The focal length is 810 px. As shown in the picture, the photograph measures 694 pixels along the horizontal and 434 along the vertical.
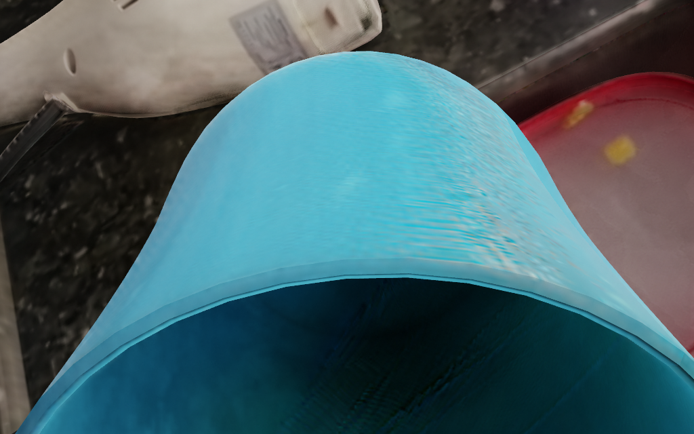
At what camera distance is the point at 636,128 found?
415 mm

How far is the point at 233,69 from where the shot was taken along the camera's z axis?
15.49 inches

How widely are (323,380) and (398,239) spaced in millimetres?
100

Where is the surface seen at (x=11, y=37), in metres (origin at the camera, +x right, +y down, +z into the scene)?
(-0.184, -0.099, 0.447)

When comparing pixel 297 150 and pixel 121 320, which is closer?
pixel 121 320

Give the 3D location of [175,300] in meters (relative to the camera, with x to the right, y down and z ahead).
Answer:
(-0.015, 0.007, 0.073)

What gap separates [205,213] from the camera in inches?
3.74

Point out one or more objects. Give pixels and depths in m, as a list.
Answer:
- dark grey strip (55, 105): 0.432 m

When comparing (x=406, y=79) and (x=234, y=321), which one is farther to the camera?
(x=234, y=321)

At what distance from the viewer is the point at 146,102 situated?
41.4cm

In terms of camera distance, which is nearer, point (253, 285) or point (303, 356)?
point (253, 285)

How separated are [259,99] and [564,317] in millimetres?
63

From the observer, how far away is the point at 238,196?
0.09 meters

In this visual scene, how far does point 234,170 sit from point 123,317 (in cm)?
3.2

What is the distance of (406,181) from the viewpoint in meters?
0.09

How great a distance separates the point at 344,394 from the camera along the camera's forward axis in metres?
0.17

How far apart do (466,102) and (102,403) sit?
0.07 m

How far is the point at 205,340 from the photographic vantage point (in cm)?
15.4
